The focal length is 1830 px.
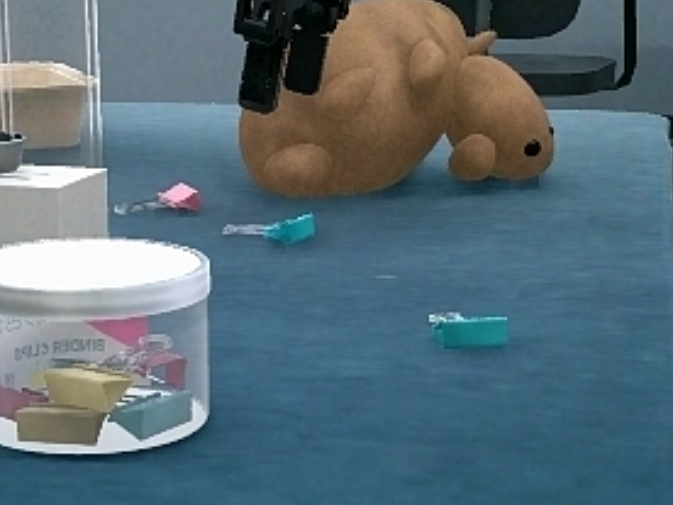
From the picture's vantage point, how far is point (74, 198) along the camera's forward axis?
94.6 centimetres

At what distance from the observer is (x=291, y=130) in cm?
121.6

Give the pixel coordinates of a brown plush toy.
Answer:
(408,98)

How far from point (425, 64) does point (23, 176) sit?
349 mm

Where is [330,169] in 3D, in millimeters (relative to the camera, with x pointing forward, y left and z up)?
(1222, 4, 55)

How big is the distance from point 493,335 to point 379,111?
0.385 meters

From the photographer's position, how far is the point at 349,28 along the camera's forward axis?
123.7 centimetres

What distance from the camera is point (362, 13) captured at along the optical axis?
124.8 centimetres

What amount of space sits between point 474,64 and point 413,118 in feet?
0.224

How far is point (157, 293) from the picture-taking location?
27.09 inches

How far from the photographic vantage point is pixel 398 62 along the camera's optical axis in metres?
1.225

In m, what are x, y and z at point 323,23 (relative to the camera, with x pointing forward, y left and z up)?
(1.107, 0.008, 0.139)

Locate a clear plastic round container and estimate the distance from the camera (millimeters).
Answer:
(167, 364), 699 millimeters

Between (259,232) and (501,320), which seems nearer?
(501,320)

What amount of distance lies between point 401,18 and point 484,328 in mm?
440

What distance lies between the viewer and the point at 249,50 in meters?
1.035

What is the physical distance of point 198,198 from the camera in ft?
3.888
